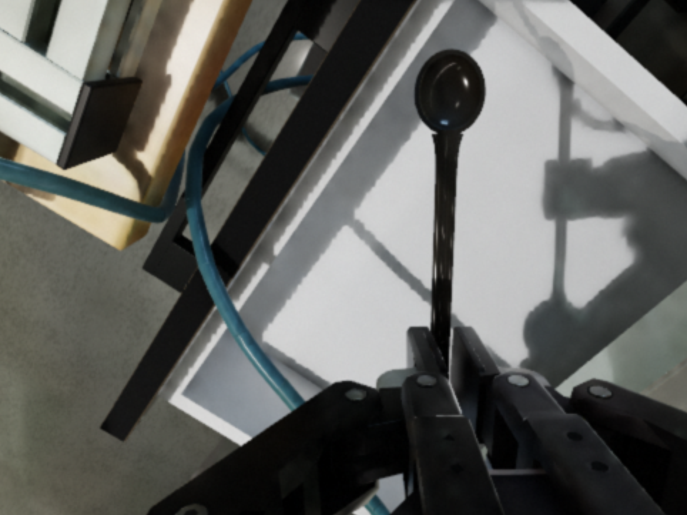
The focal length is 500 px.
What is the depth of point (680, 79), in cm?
36.5
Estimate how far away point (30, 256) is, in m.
1.236
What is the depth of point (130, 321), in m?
1.288
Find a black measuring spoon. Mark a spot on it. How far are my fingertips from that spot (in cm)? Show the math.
Where the fingertips would meet: at (439, 354), depth ≈ 17.0 cm
Black measuring spoon: at (446, 102), depth ≈ 15.5 cm
Ahead = object depth − fingertip depth = 15.5 − 17.0 = -1.5 cm
Right of the fingertips ≈ 0.0 cm
Down from the fingertips ≈ -8.0 cm
Straight-line distance = √(ahead² + right² + down²) = √((-1.5)² + 0.0² + (-8.0)²) = 8.1 cm
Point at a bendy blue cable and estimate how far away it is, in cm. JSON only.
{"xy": [194, 221], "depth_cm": 25.6}
